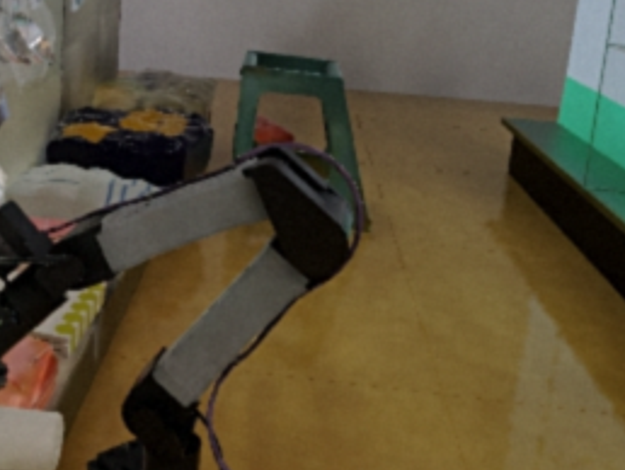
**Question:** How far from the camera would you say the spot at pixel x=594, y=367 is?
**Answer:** approximately 183 cm

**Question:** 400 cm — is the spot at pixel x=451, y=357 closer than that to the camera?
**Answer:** yes

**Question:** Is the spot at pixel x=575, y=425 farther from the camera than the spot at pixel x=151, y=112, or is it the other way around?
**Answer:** the spot at pixel x=151, y=112

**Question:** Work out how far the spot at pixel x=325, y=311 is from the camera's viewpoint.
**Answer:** approximately 192 cm

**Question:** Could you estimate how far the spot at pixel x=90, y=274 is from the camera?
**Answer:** approximately 91 cm

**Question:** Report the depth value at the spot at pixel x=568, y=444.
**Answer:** approximately 154 cm

